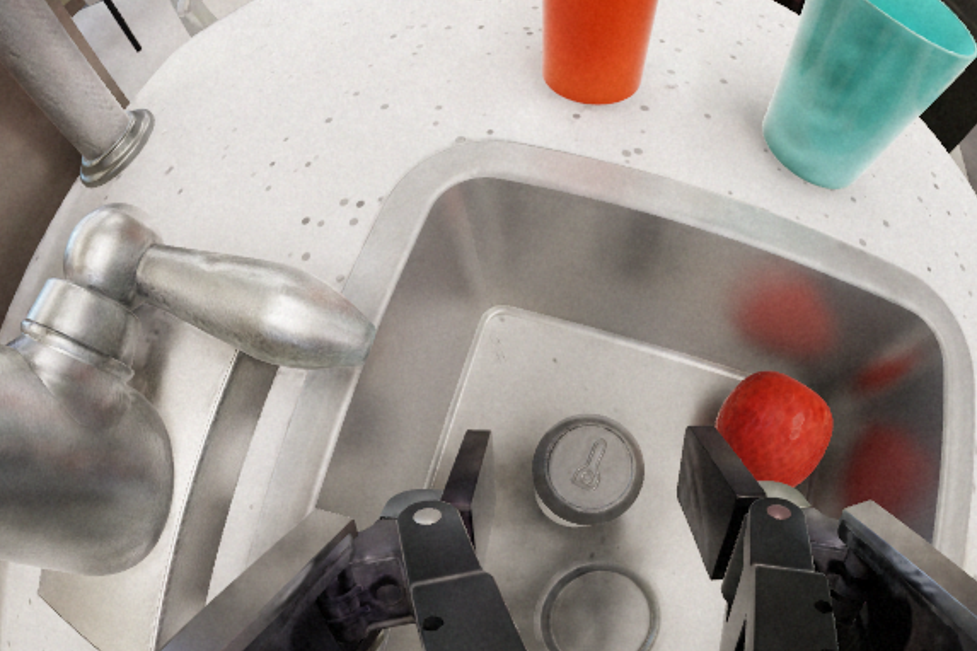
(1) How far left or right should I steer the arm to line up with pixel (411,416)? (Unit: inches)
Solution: It's 2.0 in to the left.
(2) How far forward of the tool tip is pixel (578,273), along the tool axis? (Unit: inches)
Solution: About 1.8 in, forward only.
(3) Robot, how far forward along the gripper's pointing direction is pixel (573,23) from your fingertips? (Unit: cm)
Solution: Around 1.9 cm forward.
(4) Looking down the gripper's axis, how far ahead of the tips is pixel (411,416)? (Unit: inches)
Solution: Around 0.7 in to go.
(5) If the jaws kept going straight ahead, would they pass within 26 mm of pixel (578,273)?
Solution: No
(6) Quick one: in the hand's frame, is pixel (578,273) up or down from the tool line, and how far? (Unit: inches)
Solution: Go 1.8 in up.
